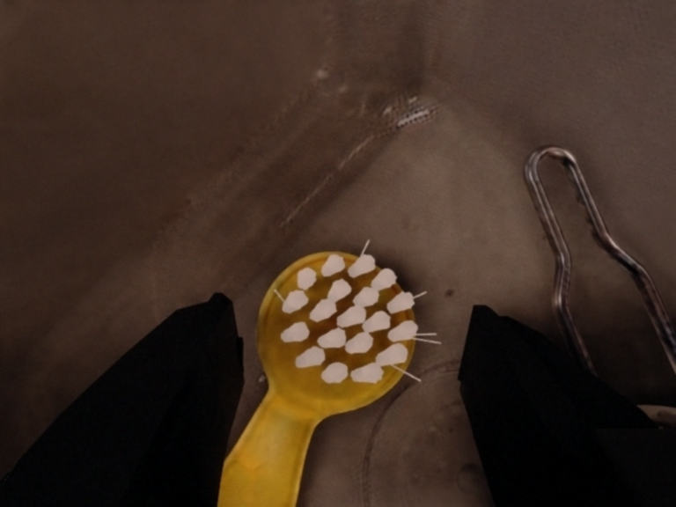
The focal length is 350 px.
Q1. What depth does the camera see the spot at pixel (584,105) at? Roughly is fine. Reply in plain English.
A1. Looking through the camera, the spot at pixel (584,105) is about 8 cm away.

Q2. From the camera, how far is the silver metal pan at (588,204)? Roughly is fine. Reply in plain English.
A2. In this image, the depth of the silver metal pan at (588,204) is roughly 7 cm.

Q3. Between the silver metal pan at (588,204) and the spot at pixel (584,105), what's the distance? Roughly is fine. Reply in plain English.
A3. Measured in 3D, the distance from the silver metal pan at (588,204) to the spot at pixel (584,105) is 2 cm.

Q4. Is the yellow brush at (342,316) less than 10 cm out from the lens? Answer yes or no.
A4. Yes.

Q5. How far is the yellow brush at (342,316) from the spot at pixel (82,182)? Roughly is fine. Reply in plain English.
A5. Measured in 3D, the distance from the yellow brush at (342,316) to the spot at pixel (82,182) is 6 cm.

Q6. Please tell me the depth of the spot at pixel (82,182) as seen from the camera. Roughly is fine. Reply in plain English.
A6. The depth of the spot at pixel (82,182) is 7 cm.

Q7. How far is the spot at pixel (97,200) from the spot at pixel (185,167)? Roughly is fine. Reply in plain English.
A7. distance from the spot at pixel (97,200) to the spot at pixel (185,167) is roughly 2 cm

